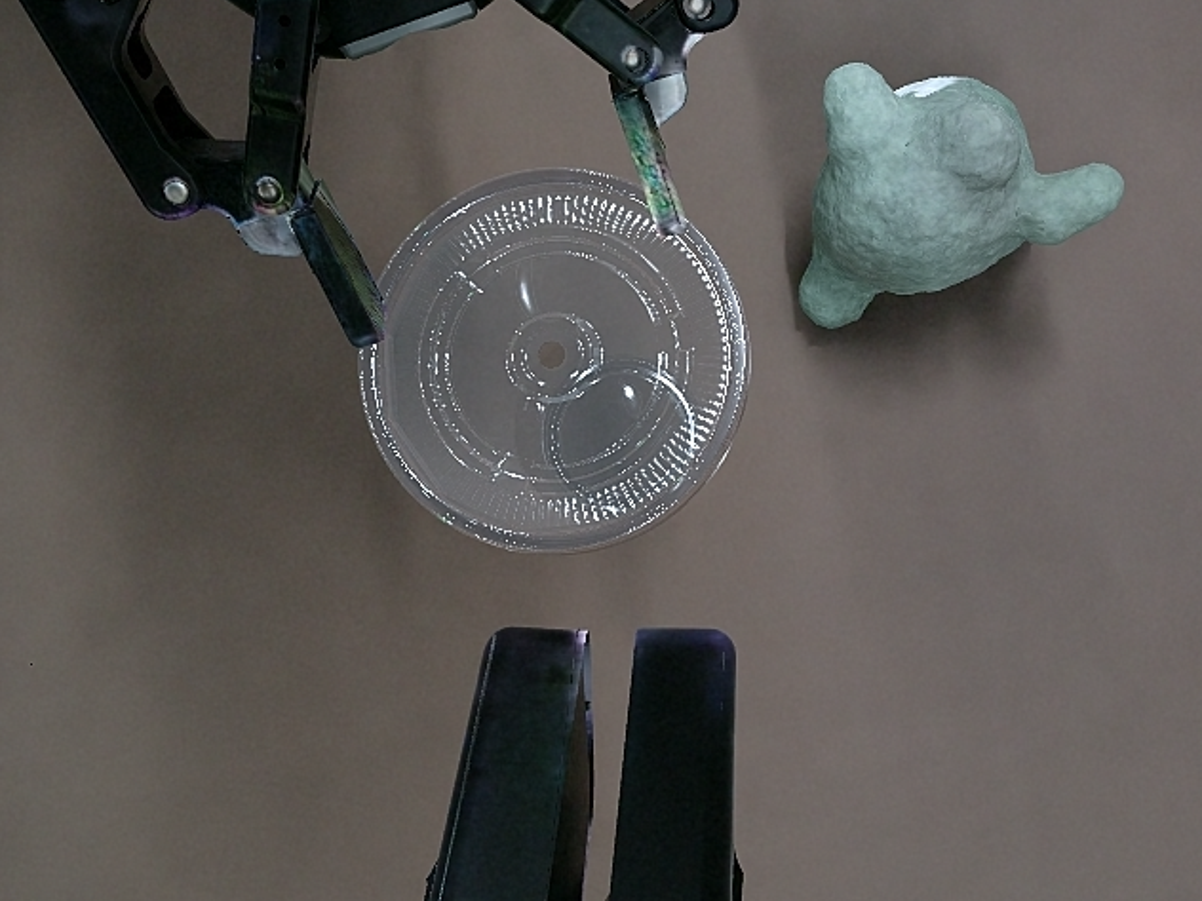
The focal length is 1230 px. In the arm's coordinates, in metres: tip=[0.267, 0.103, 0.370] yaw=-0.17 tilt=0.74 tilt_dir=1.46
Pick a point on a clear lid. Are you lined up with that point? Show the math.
Clear lid: pixel (457, 453)
Going straight down, the gripper lands at: (754, 649)
Error right in the image: about -0.071 m
Error up in the image: about 0.051 m
Image right, in the arm's axes = (cos(yaw), sin(yaw)) = (cos(-0.17), sin(-0.17)) = (0.986, -0.169)
Image up, in the arm's axes = (-sin(yaw), cos(yaw)) = (0.169, 0.986)
Move = error right * image right + error up * image up = -0.071 * (0.986, -0.169) + 0.051 * (0.169, 0.986) = (-0.061, 0.062) m
Target = tip + move = (0.267, 0.103) + (-0.061, 0.062) = (0.206, 0.165) m
Length of the move = sqrt((-0.061)^2 + 0.062^2) = 0.087 m
Lined up (within 0.02 m)? 0.087 >= 0.02, so no
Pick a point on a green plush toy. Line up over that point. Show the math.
Green plush toy: pixel (940, 162)
Going straight down, the gripper lands at: (754, 649)
Error right in the image: about 0.060 m
Error up in the image: about 0.149 m
Image right, in the arm's axes = (cos(yaw), sin(yaw)) = (cos(-0.17), sin(-0.17)) = (0.986, -0.169)
Image up, in the arm's axes = (-sin(yaw), cos(yaw)) = (0.169, 0.986)
Move = error right * image right + error up * image up = 0.060 * (0.986, -0.169) + 0.149 * (0.169, 0.986) = (0.084, 0.137) m
Target = tip + move = (0.267, 0.103) + (0.084, 0.137) = (0.351, 0.240) m
Length of the move = sqrt(0.084^2 + 0.137^2) = 0.161 m
Lined up before moving (within 0.02 m)? 0.161 >= 0.02, so no
